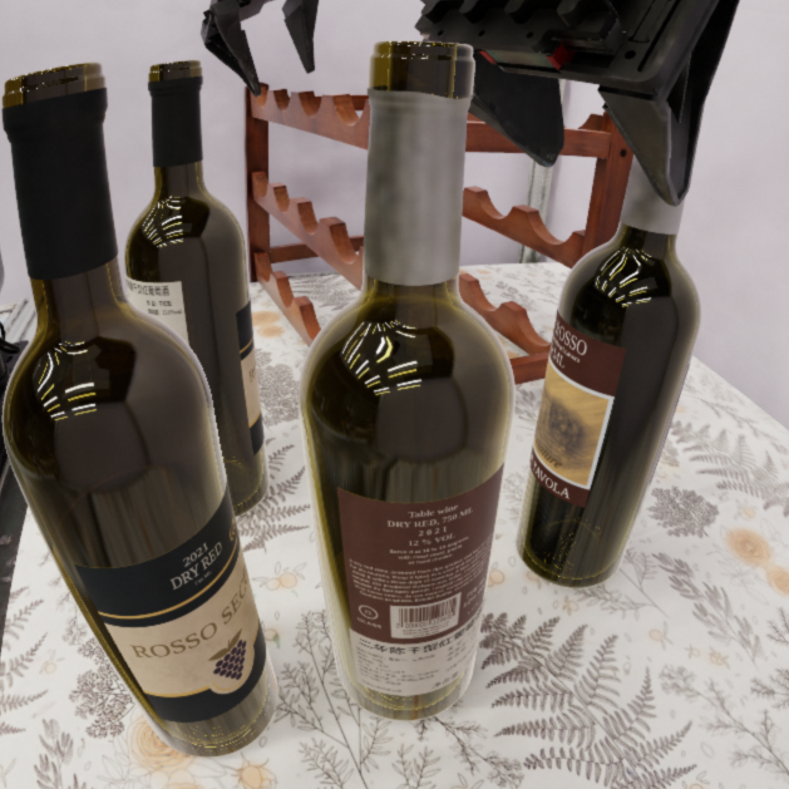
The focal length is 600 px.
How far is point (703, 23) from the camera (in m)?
0.131
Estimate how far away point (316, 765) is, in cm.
26.2
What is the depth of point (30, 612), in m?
0.300
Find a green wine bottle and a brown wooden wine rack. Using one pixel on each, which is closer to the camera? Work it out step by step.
Green wine bottle: at (625, 413), depth ≈ 29.0 cm
Brown wooden wine rack: at (311, 116), depth ≈ 45.8 cm
Comparison: 29.0 < 45.8
Closer to the camera: green wine bottle
